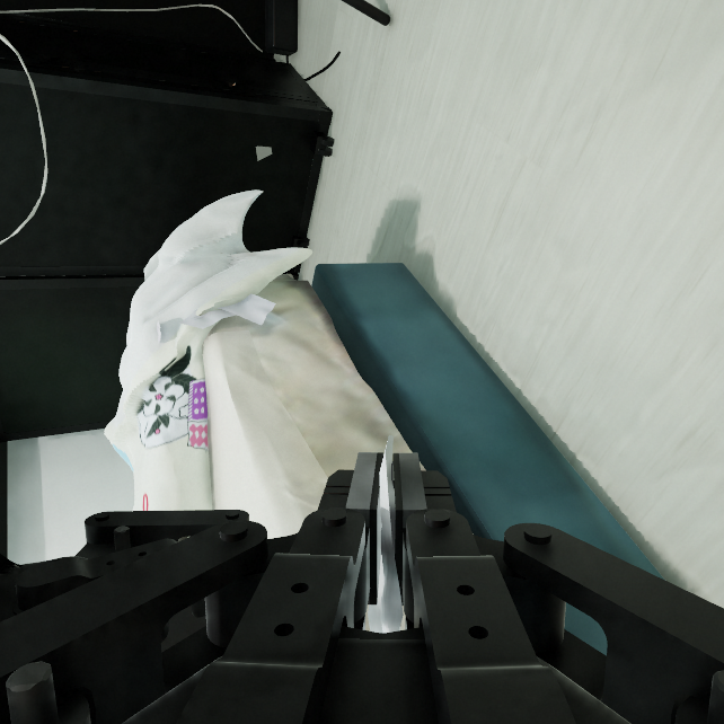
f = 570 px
If I drew a straight line from the white quilt near (186, 277) to the black box near (283, 7), how long would it be? Round it.

I get 1.09 meters.

Compare the depth of pixel (711, 484) and the white quilt near (186, 277); which is closer to the camera?

Pixel (711, 484) is nearer the lens.

I want to know how far pixel (7, 202) is from the camera. Round it.

Pixel (7, 202) sits about 1.31 meters away.

How far away does the black box near (283, 7) sit from the point where this was shot? Round it.

The depth is 1.57 meters.

Which one is less deep in the scene, pixel (434, 444) or pixel (32, 18)?

Pixel (434, 444) sits closer.

I wonder if pixel (27, 422) is further away from the camera than pixel (139, 451). (yes/no)

Yes.

Depth to pixel (581, 168), please. Round it.

Roughly 0.77 meters from the viewpoint.

